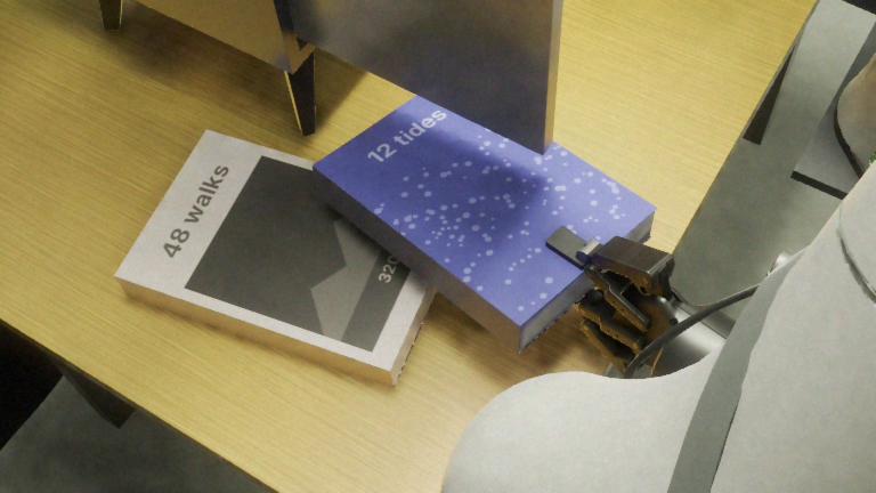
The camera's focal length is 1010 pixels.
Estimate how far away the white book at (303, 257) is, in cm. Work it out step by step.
Physical size ~ 27.1 cm
Edges: (157, 206), (432, 302)
Size in the image = sqrt((432 - 157)**2 + (302 - 206)**2) = 291 px
Distance from the camera = focal length * physical size / size in the image = 1010 * 27.1 / 291 = 94.1 cm
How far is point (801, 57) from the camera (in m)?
1.974
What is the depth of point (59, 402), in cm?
168.0
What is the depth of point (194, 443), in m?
0.858
